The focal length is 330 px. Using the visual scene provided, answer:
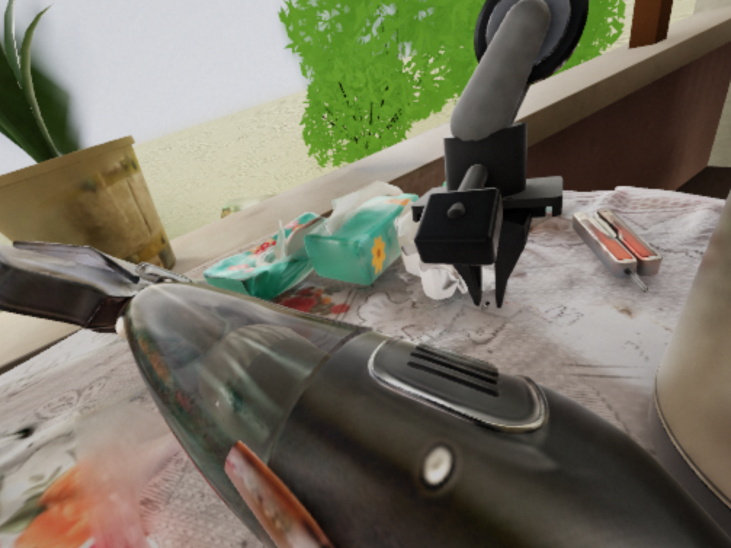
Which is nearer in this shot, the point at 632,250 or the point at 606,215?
the point at 632,250

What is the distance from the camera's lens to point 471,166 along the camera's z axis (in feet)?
0.76

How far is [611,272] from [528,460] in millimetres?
273

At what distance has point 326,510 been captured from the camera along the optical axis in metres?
0.10

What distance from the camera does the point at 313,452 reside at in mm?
114

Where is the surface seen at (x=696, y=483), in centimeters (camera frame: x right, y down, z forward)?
(14.2, 9.0, 15.3)

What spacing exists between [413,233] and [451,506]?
0.31 meters

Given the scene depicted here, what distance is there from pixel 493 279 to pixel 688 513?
0.25 meters

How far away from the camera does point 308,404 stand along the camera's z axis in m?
0.12

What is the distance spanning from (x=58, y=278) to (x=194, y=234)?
614 millimetres

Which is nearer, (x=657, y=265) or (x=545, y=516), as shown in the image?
(x=545, y=516)

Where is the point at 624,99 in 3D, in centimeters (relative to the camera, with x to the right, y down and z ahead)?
(100.0, -68.3, 134.5)

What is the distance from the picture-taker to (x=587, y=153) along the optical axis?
1.33m

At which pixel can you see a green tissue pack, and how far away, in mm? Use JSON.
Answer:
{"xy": [342, 246], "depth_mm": 361}

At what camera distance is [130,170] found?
54.0 centimetres

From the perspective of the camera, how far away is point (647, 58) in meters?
1.18

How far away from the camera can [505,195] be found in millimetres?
238

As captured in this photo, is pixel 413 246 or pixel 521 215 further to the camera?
pixel 413 246
